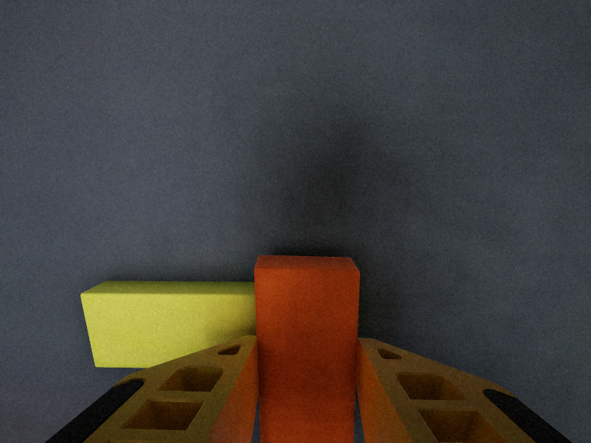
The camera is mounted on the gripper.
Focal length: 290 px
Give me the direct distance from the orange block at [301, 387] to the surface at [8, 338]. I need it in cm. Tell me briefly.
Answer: 12.3 centimeters
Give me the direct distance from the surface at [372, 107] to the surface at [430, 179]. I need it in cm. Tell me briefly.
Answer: 3.1 centimeters
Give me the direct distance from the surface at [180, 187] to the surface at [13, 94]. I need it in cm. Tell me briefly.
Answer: 6.3 centimeters
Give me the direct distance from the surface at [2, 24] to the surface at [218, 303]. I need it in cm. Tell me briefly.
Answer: 11.5 centimeters
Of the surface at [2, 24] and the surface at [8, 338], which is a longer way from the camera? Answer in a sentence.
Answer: I think the surface at [8, 338].
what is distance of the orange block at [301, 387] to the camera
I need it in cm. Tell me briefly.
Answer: Maybe 8.6 centimeters.
